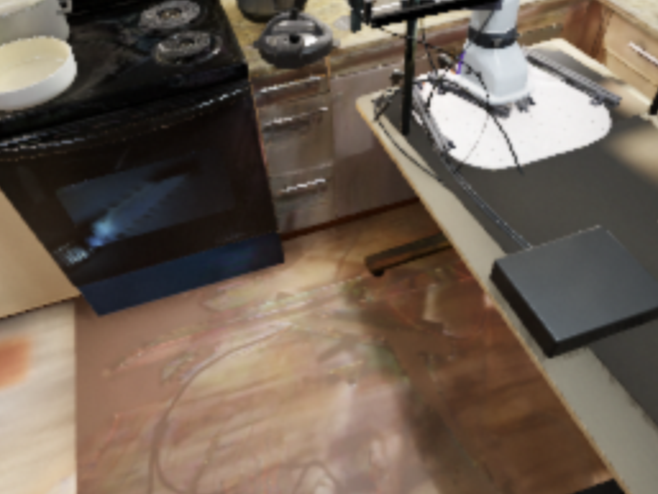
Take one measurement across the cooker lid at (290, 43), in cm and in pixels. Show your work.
True size ≈ 19.0 cm
Edges: (266, 63), (320, 20)
Apparent size = √((320 − 266)² + (63 − 20)²) = 69 px
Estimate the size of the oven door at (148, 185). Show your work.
True size ≈ 74.6 cm
Edges: (23, 217), (263, 157)
Apparent size = √((263 − 23)² + (217 − 157)²) = 247 px
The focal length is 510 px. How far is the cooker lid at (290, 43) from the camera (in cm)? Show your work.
Distance = focal length × true size / apparent size = 510 × 19.0 / 69 = 140.4 cm
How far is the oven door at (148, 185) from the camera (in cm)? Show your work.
Distance = focal length × true size / apparent size = 510 × 74.6 / 247 = 154.0 cm
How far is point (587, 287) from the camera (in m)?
0.915
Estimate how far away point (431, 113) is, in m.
1.329
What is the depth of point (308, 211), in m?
1.979
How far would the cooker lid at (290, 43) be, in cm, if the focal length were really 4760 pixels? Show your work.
Distance = focal length × true size / apparent size = 4760 × 19.0 / 69 = 1310.7 cm
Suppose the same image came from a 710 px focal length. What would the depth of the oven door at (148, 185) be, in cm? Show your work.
Distance = focal length × true size / apparent size = 710 × 74.6 / 247 = 214.4 cm
